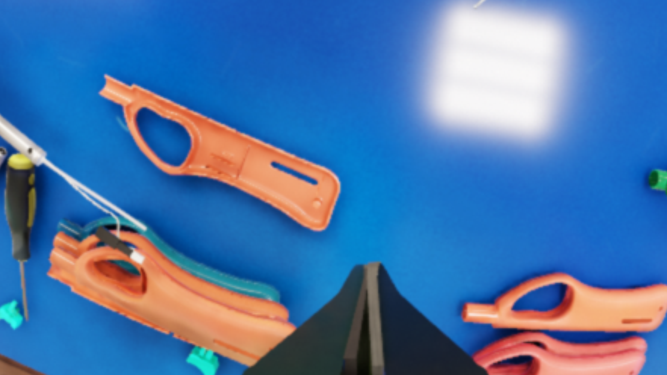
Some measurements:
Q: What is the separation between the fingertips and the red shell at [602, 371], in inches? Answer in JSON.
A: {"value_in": 7.7}
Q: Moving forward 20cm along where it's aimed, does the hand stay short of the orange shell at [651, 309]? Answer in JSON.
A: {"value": false}
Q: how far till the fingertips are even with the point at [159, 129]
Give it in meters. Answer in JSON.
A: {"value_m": 0.086}
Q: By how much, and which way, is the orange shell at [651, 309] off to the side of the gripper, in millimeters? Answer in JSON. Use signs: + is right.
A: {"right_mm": 188}
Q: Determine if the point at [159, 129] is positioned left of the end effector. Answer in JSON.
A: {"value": true}
